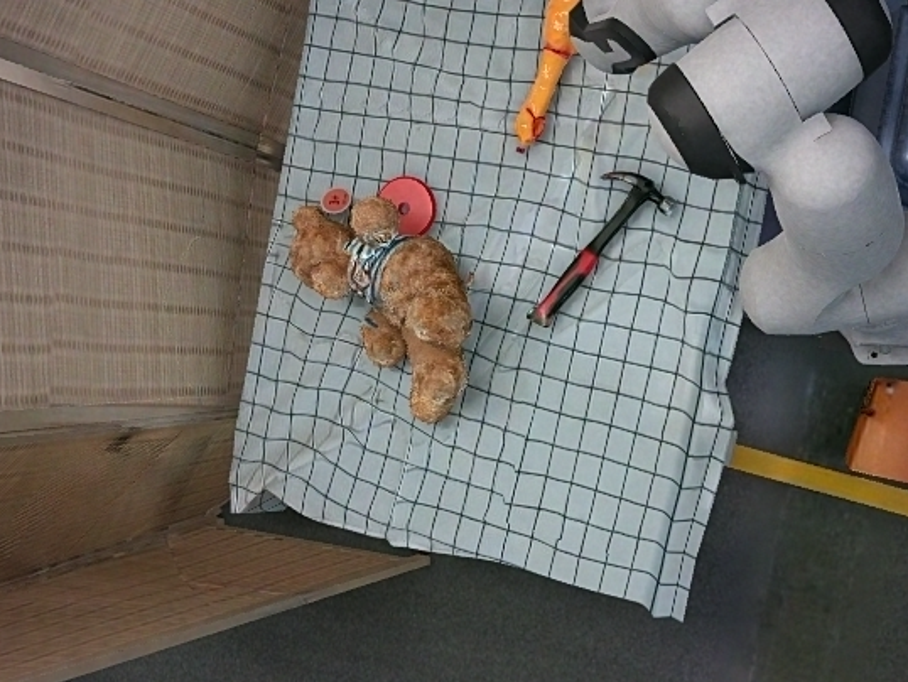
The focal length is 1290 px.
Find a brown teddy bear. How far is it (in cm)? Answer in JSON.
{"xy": [373, 264], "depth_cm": 181.7}
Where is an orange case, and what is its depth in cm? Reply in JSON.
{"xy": [907, 421], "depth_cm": 237.7}
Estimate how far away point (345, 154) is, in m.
1.94
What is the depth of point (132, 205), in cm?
192.9
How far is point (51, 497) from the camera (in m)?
1.98
